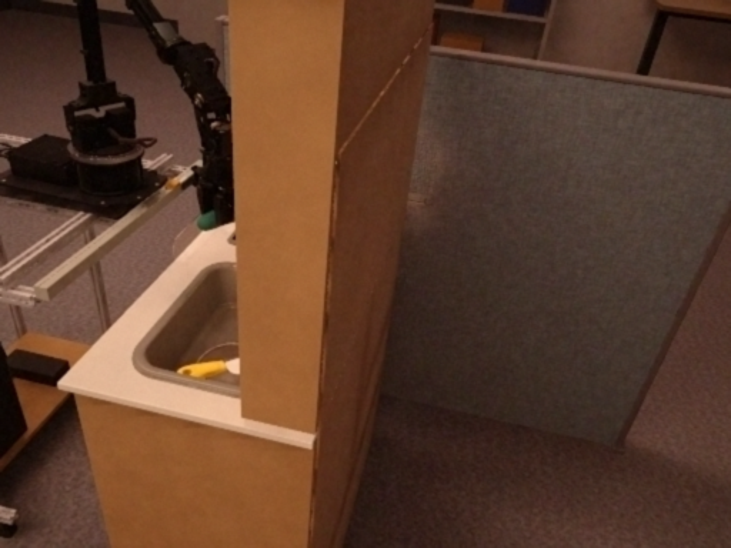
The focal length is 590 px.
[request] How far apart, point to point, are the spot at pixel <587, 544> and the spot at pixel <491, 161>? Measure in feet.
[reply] They're about 2.7 ft apart.
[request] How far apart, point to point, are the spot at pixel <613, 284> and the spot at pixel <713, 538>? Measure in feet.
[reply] They're about 2.0 ft apart.
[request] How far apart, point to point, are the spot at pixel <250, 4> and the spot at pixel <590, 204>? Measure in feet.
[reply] They're about 3.1 ft apart.
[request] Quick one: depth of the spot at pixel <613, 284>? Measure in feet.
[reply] The depth is 4.1 ft.
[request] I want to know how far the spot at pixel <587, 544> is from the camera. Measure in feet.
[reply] The camera is 4.1 ft from the spot at pixel <587, 544>.
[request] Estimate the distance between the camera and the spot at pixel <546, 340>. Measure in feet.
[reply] I'd say 4.4 ft.
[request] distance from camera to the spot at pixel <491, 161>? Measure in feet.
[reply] Around 3.8 ft.
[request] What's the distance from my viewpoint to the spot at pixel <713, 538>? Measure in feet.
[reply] It's about 4.2 ft away.
